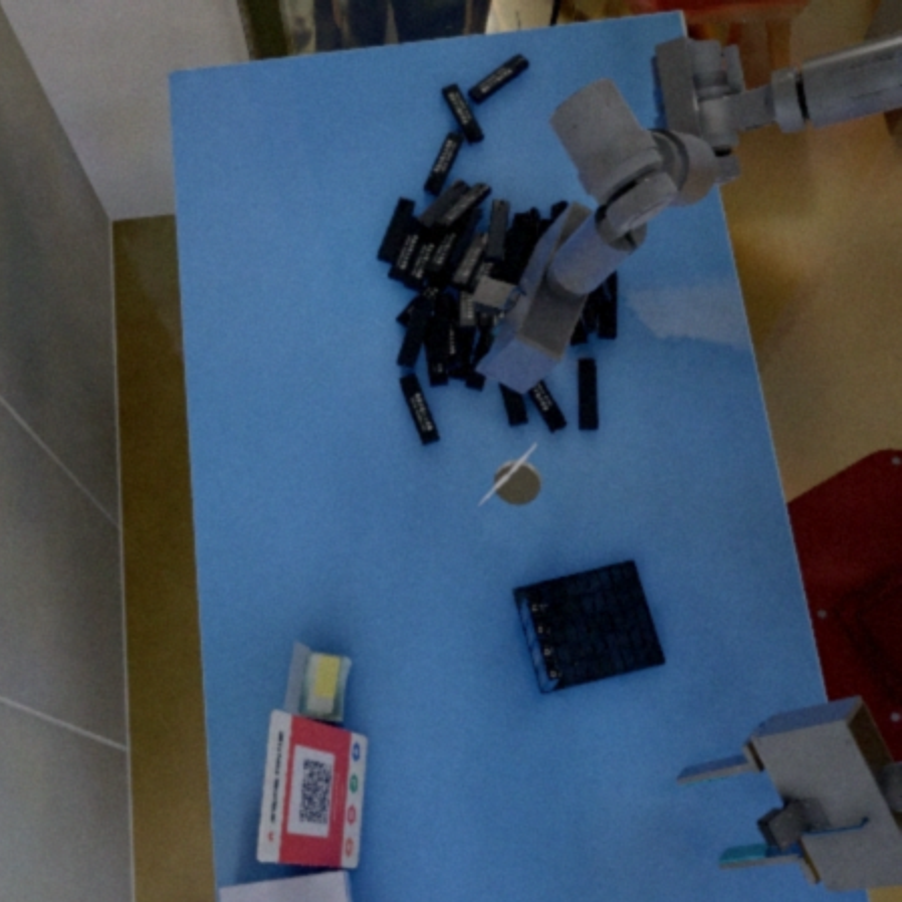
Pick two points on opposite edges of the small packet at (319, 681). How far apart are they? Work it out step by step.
Real span ≈ 5.5 cm
Opposite edges: (289, 677), (345, 685)
Apparent span = √((345 - 289)² + (685 - 677)²) = 57 px
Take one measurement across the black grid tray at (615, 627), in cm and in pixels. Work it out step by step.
Real span ≈ 11.0 cm
Opposite edges: (575, 572), (602, 680)
Apparent span = √((602 - 575)² + (680 - 572)²) = 111 px
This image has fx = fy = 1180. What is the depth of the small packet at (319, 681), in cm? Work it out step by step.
Depth = focal length · real span / apparent span = 1180 · 5.5 / 57 = 113.9 cm
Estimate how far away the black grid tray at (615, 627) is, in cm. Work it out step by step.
Depth = focal length · real span / apparent span = 1180 · 11.0 / 111 = 116.9 cm
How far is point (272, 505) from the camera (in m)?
1.218
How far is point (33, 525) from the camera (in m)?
1.656
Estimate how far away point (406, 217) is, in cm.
129.5
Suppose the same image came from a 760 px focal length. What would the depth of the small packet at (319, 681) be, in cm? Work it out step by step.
Depth = focal length · real span / apparent span = 760 · 5.5 / 57 = 73.3 cm
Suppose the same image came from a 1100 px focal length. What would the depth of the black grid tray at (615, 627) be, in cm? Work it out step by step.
Depth = focal length · real span / apparent span = 1100 · 11.0 / 111 = 109.0 cm
